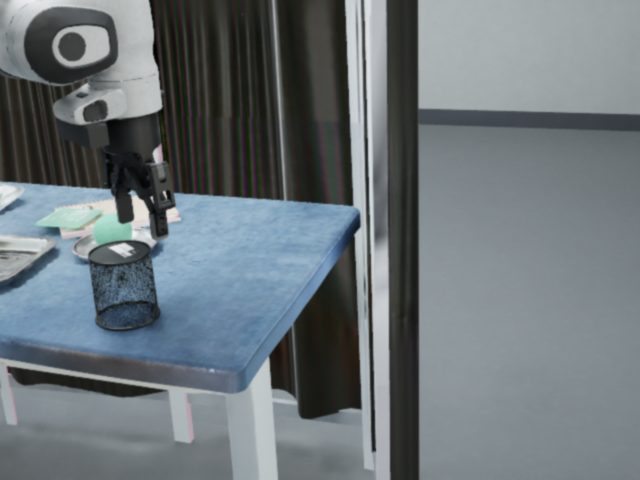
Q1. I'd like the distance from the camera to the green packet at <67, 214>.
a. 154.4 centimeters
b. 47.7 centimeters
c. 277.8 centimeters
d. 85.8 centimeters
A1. a

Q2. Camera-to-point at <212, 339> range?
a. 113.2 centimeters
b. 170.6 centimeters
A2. a

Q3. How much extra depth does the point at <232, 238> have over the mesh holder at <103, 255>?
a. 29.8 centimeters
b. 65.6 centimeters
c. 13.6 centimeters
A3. a

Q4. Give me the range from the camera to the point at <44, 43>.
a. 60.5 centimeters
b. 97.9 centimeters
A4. b

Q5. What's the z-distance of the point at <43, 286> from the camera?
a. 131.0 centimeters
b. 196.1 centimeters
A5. a

